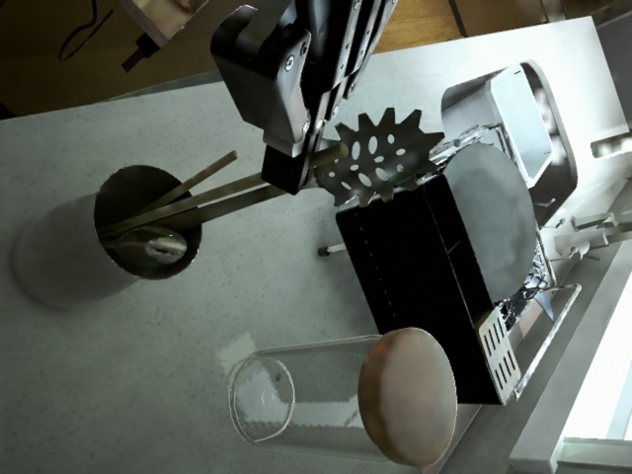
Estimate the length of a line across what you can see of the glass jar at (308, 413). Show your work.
True size ≈ 10.4 cm
Edges: (303, 343), (311, 455)
Apparent size = √((311 - 303)² + (455 - 343)²) = 112 px
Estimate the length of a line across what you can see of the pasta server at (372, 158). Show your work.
True size ≈ 5.9 cm
Edges: (362, 113), (381, 198)
Apparent size = √((381 - 362)² + (198 - 113)²) = 87 px
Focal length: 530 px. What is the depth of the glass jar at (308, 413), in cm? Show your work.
Distance from the camera = focal length · true size / apparent size = 530 · 10.4 / 112 = 49.2 cm
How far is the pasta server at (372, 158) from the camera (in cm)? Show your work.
Distance from the camera = focal length · true size / apparent size = 530 · 5.9 / 87 = 35.9 cm
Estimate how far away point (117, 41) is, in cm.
161.1
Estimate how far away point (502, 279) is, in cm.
77.8
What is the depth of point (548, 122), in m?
1.623
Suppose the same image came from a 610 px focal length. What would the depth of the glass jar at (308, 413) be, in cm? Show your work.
Distance from the camera = focal length · true size / apparent size = 610 · 10.4 / 112 = 56.6 cm
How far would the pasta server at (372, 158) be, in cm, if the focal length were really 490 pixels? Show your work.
Distance from the camera = focal length · true size / apparent size = 490 · 5.9 / 87 = 33.2 cm
